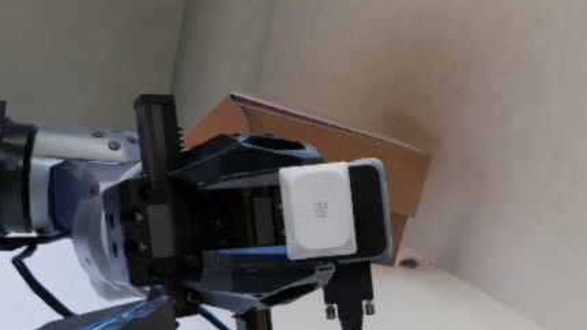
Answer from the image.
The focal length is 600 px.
Query: To get my fingers lined up with the keycap at pixel <323, 220>, which way and how far do I move sideways (cm)? No need to be exact. Reply in plain English.
Result: Probably 2 cm to the left.
Query: Pixel <176, 254> is on the left or the right of the end effector? Reply in plain English.
Result: Looks like left.
Query: Looking down the gripper's axis, how far ahead of the tips is the keycap at pixel <323, 220> (cm)? No need to be exact. Reply in plain English.
Result: 4 cm ahead.
